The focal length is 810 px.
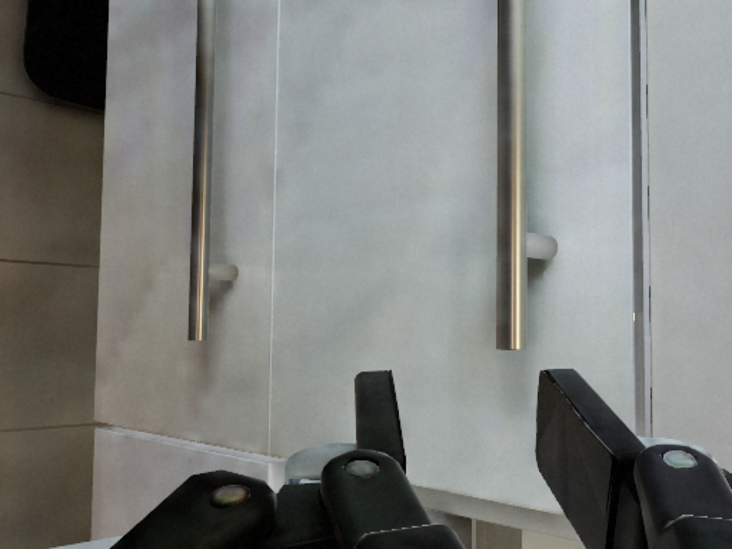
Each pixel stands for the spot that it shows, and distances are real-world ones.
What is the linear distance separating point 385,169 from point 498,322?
132 millimetres

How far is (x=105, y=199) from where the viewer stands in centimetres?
66.9

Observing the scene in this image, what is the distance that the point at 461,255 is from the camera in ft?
1.270

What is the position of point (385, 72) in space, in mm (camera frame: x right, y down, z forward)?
(10, -108, 434)

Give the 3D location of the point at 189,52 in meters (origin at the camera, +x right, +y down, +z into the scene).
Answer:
(-0.127, -0.160, 0.584)

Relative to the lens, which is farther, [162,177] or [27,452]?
[27,452]

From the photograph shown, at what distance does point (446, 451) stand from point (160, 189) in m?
0.323

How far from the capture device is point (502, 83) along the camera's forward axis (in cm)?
33.5

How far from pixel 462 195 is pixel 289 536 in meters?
0.293

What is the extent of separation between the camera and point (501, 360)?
0.366m

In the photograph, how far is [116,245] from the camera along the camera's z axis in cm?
64.9

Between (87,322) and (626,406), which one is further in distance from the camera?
(87,322)

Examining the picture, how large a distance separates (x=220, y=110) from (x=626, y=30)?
0.299 meters

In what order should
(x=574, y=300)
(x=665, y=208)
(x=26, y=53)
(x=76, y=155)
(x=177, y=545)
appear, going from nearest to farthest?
(x=177, y=545), (x=665, y=208), (x=574, y=300), (x=26, y=53), (x=76, y=155)

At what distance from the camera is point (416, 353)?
0.404 m

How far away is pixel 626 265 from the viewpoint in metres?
0.323

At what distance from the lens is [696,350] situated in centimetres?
29.9
